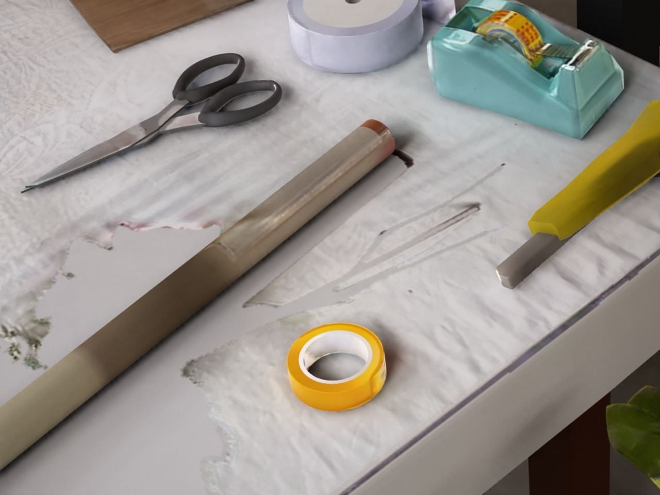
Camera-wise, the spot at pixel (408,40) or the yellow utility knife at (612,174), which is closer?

the yellow utility knife at (612,174)

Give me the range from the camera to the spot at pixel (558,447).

1066 mm

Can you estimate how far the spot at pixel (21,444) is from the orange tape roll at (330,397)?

149 mm

